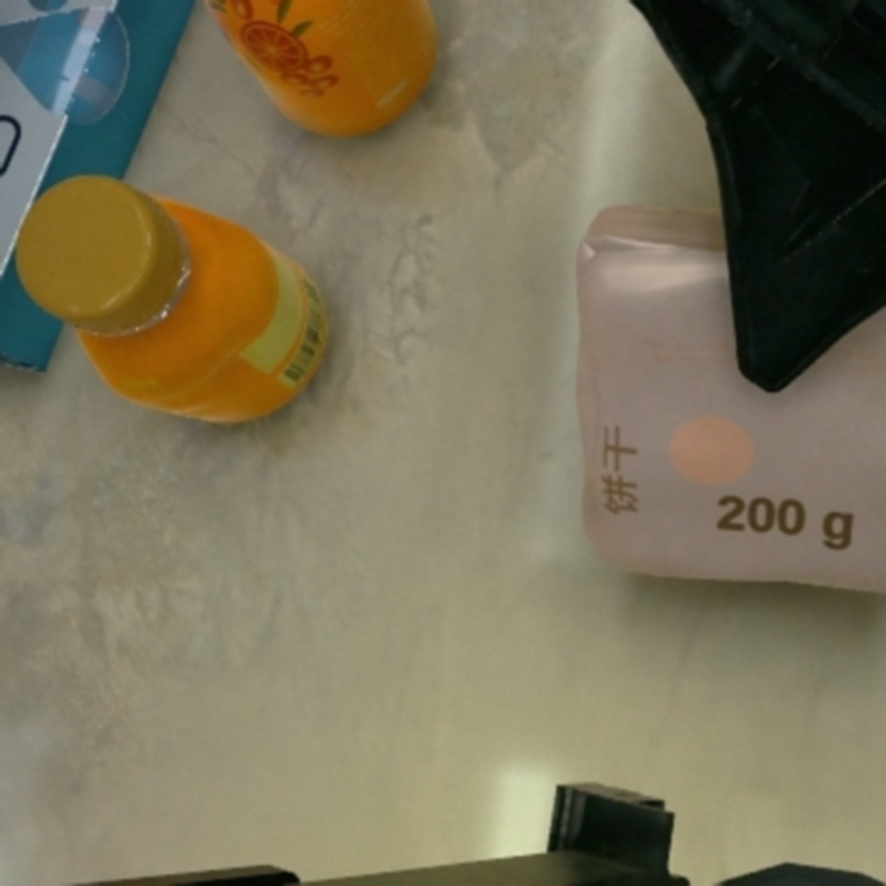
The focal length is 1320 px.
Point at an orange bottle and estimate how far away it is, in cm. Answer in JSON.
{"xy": [271, 312], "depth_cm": 39.7}
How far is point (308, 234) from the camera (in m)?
0.465
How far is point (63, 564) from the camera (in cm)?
45.6
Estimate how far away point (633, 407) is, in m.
0.346
